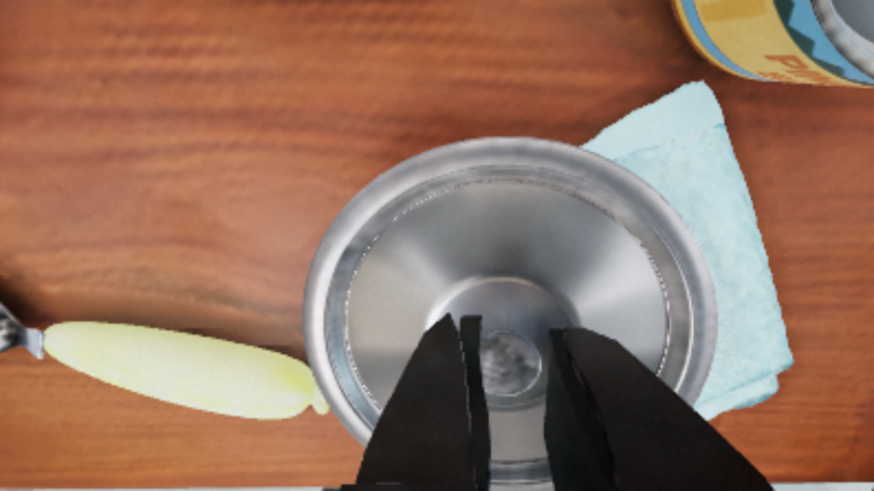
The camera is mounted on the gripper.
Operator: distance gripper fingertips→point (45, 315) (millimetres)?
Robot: 164 mm
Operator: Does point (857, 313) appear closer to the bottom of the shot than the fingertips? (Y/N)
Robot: N
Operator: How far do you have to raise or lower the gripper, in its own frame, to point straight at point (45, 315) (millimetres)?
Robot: 22 mm down
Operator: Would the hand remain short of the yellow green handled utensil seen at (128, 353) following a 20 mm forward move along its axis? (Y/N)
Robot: Y
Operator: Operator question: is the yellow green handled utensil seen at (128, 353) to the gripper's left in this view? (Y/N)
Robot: Y
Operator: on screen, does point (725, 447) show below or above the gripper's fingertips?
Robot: below
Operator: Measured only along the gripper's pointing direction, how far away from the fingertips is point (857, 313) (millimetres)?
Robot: 58 mm
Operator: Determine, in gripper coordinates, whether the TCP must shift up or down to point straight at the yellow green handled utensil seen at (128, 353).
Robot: down
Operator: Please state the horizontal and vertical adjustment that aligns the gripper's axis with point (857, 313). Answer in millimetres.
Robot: 125 mm right, 20 mm down
